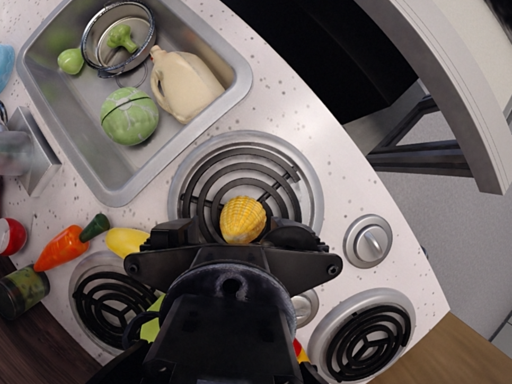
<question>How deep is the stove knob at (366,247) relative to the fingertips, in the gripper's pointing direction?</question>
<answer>about 1.6 inches</answer>
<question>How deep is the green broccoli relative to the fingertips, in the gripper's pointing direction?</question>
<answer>about 3.4 inches</answer>
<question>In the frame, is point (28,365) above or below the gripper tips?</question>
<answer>below</answer>
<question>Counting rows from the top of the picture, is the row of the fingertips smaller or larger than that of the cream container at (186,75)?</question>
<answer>larger</answer>
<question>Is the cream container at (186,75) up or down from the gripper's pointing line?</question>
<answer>up</answer>
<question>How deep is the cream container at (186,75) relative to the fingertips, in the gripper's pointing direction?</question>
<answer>about 3.0 inches</answer>
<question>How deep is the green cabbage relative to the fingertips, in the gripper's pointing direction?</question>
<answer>about 2.2 inches</answer>
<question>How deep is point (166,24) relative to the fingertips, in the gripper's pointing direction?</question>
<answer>about 3.5 inches</answer>
